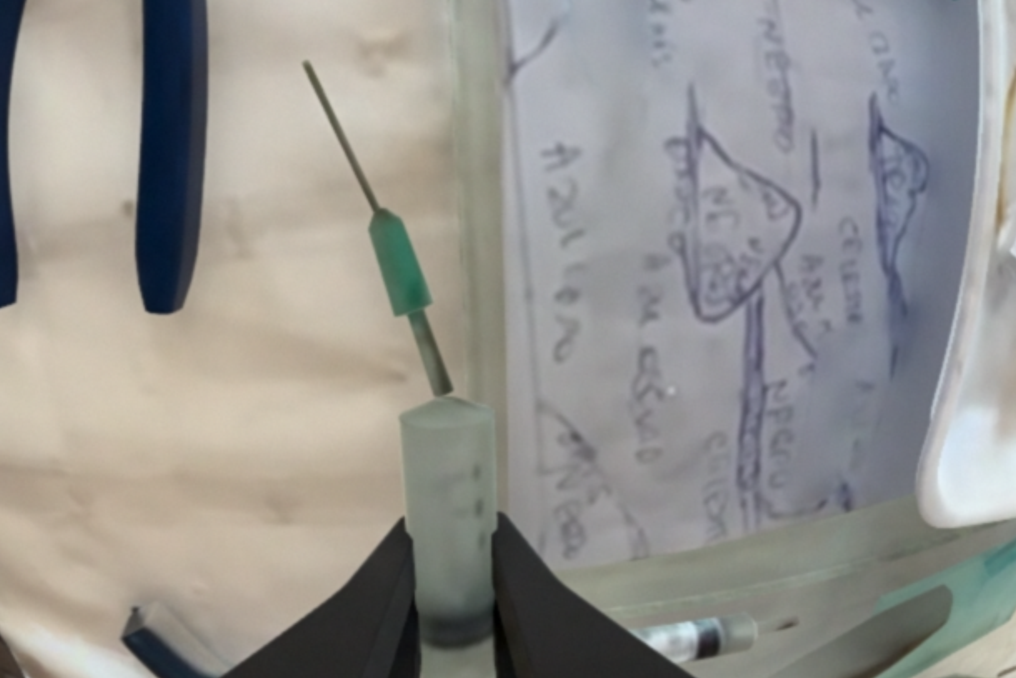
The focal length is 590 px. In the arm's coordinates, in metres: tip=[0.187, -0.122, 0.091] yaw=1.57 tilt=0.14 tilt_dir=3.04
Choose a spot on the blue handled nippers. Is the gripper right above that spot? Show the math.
Blue handled nippers: at (172, 4)
Going straight down, the gripper lands at: (453, 496)
Offset right in the image ≈ -0.046 m
Offset up in the image ≈ 0.104 m
Image right, in the arm's axes = (cos(yaw), sin(yaw)) = (cos(1.57), sin(1.57)) = (0.001, 1.000)
Image up, in the arm's axes = (-sin(yaw), cos(yaw)) = (-1.000, 0.001)
Move = offset right * image right + offset up * image up = -0.046 * (0.001, 1.000) + 0.104 * (-1.000, 0.001) = (-0.104, -0.046) m
Target = tip + move = (0.187, -0.122) + (-0.104, -0.046) = (0.083, -0.168) m
Length of the move = sqrt((-0.104)^2 + (-0.046)^2) = 0.114 m
Lined up (within 0.02 m)? 0.114 >= 0.02, so no
